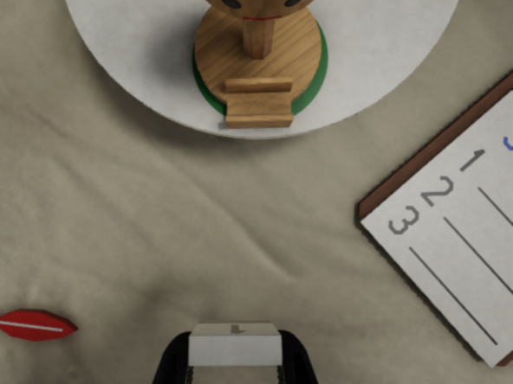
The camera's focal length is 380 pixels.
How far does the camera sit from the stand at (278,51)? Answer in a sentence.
Relative to the camera, the stand at (278,51) sits at a depth of 15.6 cm.
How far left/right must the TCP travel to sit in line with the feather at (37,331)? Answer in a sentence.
The sideways correction needed to align the end effector with the feather at (37,331) is 12.2 cm left.
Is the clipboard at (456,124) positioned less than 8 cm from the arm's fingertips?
no
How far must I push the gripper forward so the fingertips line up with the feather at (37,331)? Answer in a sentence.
The approach-axis offset between the TCP and the feather at (37,331) is 7.5 cm.
